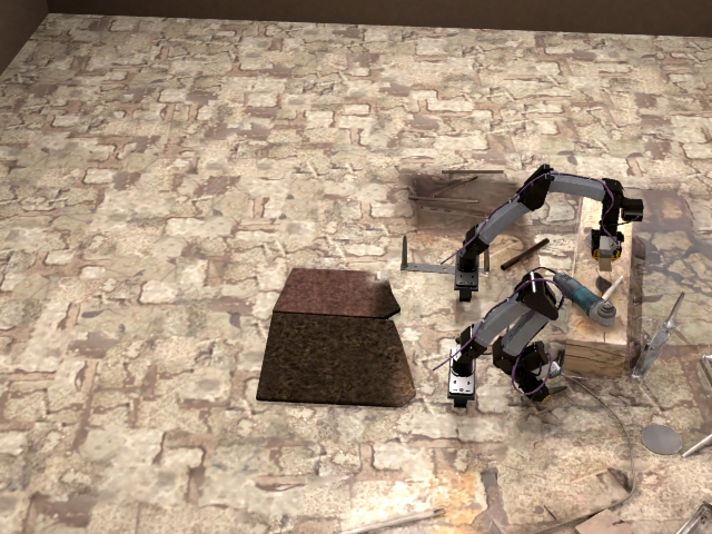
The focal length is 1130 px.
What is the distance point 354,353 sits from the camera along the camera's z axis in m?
3.622

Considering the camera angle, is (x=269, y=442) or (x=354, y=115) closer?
(x=269, y=442)

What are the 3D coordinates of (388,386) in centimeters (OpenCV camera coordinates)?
(10.2, 37.1, 349.2)

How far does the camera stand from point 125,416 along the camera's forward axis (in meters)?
3.425

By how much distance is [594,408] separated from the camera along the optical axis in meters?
3.437

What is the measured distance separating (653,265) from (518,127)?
1.058 metres

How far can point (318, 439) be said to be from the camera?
10.954 ft

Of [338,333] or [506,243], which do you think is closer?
[338,333]

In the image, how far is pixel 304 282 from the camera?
12.890 feet

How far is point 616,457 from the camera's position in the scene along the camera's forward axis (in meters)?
3.273

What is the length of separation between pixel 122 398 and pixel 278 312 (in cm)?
61.4

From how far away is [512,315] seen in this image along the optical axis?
321.4 centimetres

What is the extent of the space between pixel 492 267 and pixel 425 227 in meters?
0.339

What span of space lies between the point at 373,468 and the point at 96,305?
47.74 inches

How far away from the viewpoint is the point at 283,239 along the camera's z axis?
416.5 centimetres

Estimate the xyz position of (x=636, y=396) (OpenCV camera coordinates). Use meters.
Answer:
(0.868, 0.400, 3.477)

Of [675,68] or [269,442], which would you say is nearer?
[269,442]
